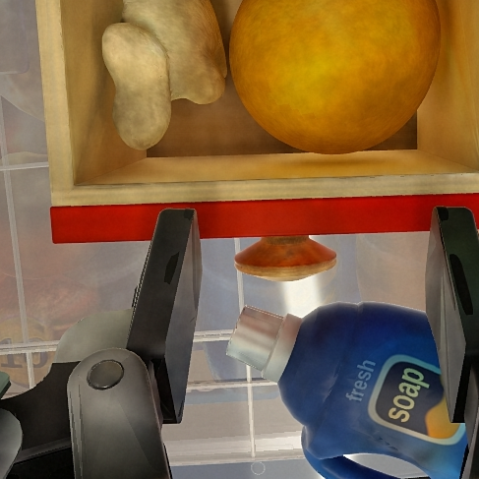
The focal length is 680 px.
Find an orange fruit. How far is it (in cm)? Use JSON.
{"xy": [313, 45], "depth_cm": 18.6}
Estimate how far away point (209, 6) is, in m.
0.212
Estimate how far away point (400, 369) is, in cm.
22.5
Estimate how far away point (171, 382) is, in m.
0.115
